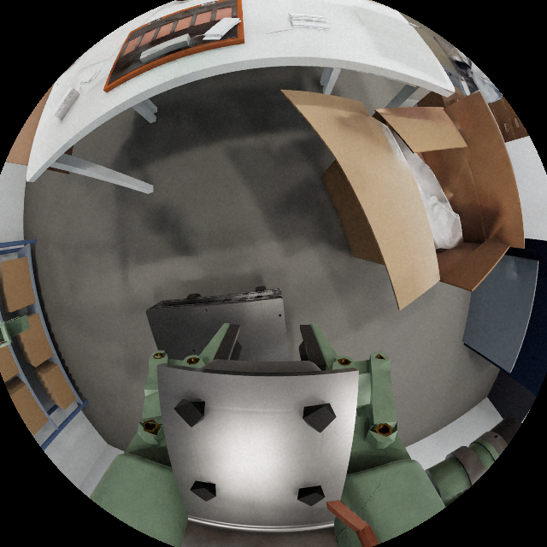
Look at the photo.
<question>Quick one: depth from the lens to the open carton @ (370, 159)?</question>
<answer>33.0 cm</answer>
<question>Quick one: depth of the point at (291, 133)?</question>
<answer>88.1 cm</answer>
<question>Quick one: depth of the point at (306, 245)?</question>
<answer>98.8 cm</answer>
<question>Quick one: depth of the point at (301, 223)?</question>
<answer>96.8 cm</answer>
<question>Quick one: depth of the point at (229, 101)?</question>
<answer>83.5 cm</answer>
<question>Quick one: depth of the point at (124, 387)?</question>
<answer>117.6 cm</answer>
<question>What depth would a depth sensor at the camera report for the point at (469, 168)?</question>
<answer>33.3 cm</answer>
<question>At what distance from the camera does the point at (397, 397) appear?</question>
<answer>119.6 cm</answer>
